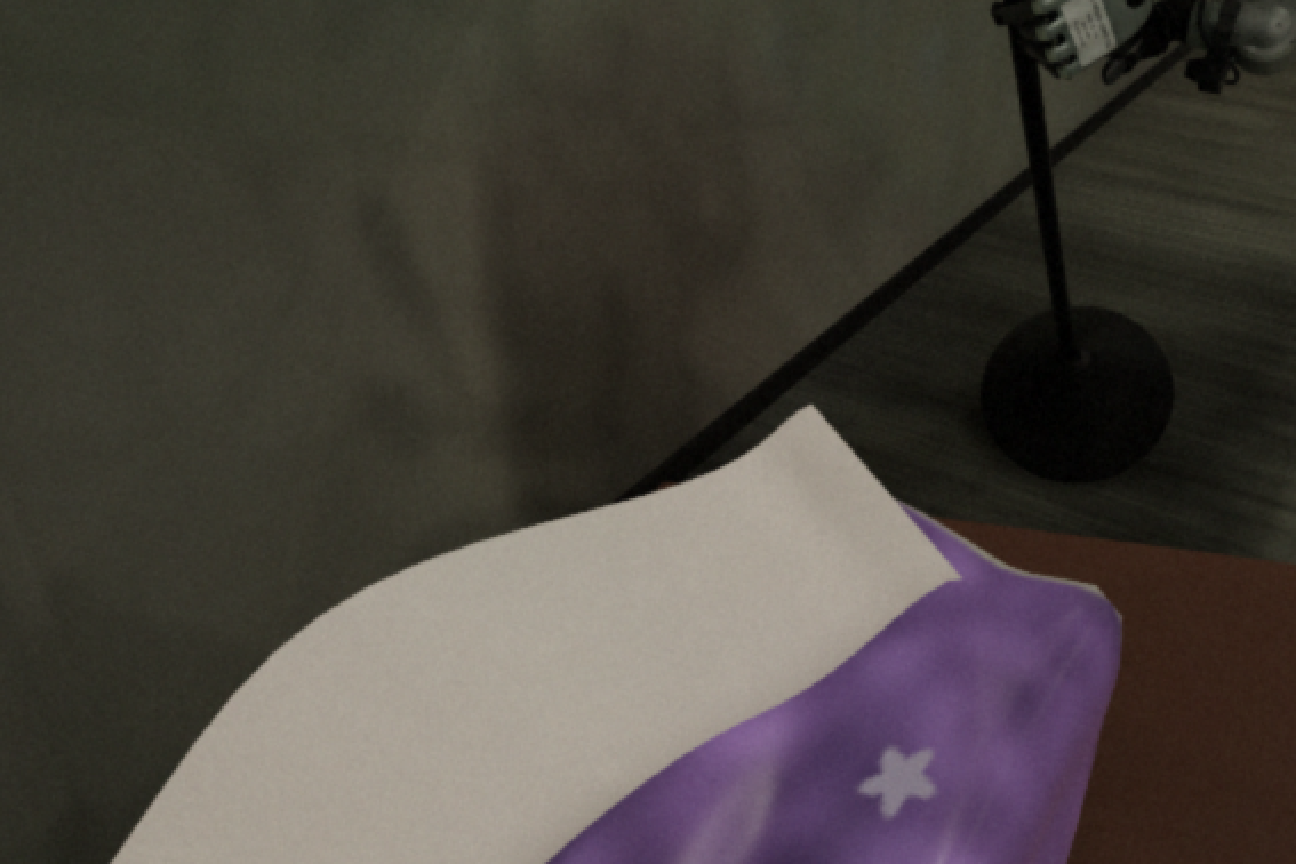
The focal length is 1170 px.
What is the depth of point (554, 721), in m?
0.180
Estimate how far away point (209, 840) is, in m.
0.151
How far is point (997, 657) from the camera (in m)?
0.211
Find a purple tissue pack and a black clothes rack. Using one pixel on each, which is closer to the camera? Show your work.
Purple tissue pack: pixel (773, 693), depth: about 19.9 cm
Black clothes rack: pixel (1091, 394), depth: about 158.6 cm
Compare the depths: 19.9 < 158.6
Closer: purple tissue pack
